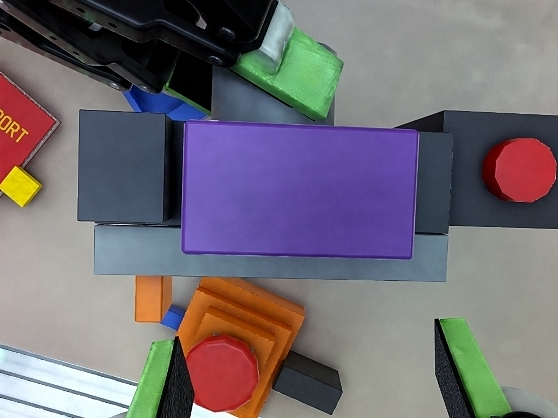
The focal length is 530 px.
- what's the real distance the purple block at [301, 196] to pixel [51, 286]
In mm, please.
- 427mm
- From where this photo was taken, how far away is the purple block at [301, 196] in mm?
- 102mm from the camera.
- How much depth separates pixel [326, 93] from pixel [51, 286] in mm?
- Roughly 291mm farther from the camera.
